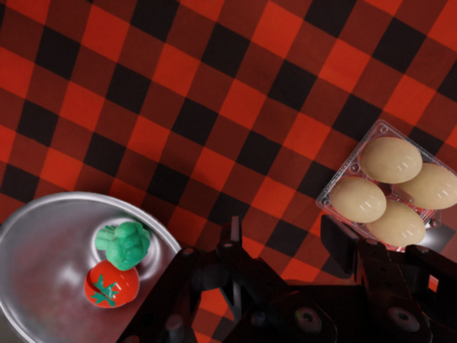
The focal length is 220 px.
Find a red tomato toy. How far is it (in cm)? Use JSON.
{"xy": [111, 284], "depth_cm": 24.6}
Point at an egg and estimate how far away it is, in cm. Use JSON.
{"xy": [374, 156], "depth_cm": 20.8}
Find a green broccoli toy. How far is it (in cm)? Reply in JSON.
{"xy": [127, 246], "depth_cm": 23.5}
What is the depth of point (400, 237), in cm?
20.7
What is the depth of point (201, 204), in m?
0.271
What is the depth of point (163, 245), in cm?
28.1
